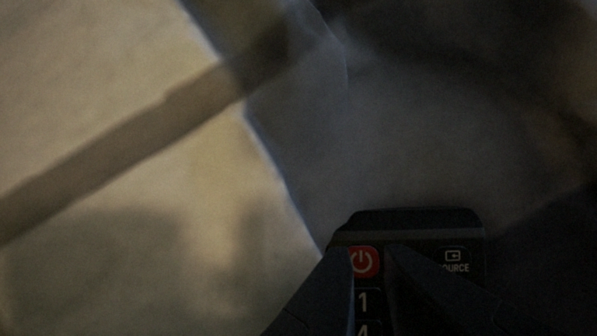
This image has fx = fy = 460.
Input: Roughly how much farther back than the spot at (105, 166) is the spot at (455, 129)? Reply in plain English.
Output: Looks like 0.024 m.
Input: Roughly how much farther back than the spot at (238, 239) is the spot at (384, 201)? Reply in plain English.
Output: Looks like 0.023 m.
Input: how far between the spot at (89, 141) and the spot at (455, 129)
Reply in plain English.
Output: 0.096 m or so.
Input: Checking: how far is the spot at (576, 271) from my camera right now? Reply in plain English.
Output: Roughly 0.124 m from the viewpoint.
